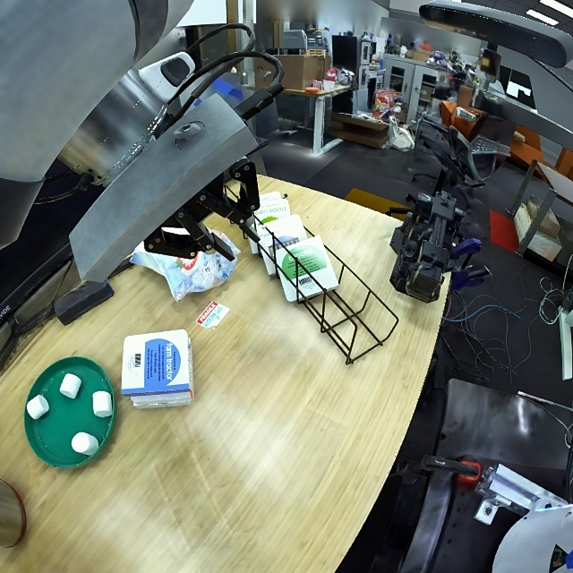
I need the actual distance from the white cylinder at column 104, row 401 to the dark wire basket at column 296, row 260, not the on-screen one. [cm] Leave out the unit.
34.3
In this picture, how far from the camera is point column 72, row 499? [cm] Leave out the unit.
25.2
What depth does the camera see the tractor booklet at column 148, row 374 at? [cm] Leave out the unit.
35.4
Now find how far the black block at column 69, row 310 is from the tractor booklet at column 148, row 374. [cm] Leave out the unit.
24.2
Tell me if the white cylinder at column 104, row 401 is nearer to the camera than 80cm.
yes
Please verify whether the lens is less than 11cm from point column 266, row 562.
no
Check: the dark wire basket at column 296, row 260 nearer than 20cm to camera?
no
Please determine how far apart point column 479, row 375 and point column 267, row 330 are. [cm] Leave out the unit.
125.0
